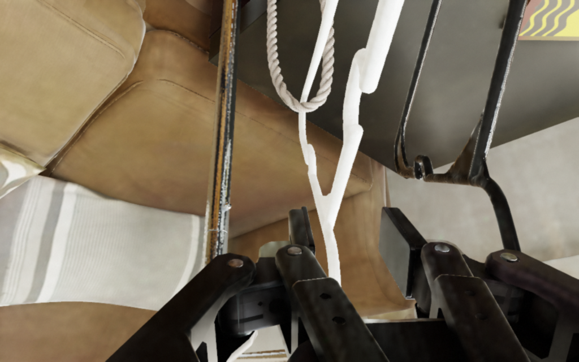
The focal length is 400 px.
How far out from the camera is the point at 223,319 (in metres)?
0.119

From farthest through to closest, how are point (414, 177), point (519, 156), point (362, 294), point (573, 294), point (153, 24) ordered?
point (519, 156) > point (362, 294) > point (153, 24) > point (414, 177) > point (573, 294)

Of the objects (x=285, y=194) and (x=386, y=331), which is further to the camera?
(x=285, y=194)

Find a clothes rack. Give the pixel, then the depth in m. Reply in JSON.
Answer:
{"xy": [228, 98], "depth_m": 0.458}

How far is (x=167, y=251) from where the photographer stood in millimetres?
1101

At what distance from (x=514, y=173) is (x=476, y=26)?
0.768 m

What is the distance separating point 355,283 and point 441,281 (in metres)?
0.923

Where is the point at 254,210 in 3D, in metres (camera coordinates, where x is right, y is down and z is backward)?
(-0.100, 0.082, -1.128)

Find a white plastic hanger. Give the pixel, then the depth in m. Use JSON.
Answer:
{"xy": [365, 65], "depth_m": 0.138}

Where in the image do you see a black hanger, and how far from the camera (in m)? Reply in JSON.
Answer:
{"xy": [472, 165], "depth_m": 0.216}

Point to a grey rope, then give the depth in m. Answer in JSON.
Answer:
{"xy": [319, 98], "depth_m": 0.405}

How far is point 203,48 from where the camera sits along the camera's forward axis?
2.472 feet

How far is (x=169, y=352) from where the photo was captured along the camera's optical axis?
0.277 feet

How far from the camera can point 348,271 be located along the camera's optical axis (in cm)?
100.6

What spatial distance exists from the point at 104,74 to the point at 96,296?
0.649 metres

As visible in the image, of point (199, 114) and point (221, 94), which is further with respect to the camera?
point (199, 114)

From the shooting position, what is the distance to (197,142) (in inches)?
31.11

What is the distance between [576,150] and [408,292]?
1.183 m

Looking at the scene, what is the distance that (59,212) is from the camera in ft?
2.984

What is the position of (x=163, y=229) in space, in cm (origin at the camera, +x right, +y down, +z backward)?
(-34.5, 13.4, -109.7)

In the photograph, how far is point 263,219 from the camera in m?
1.200
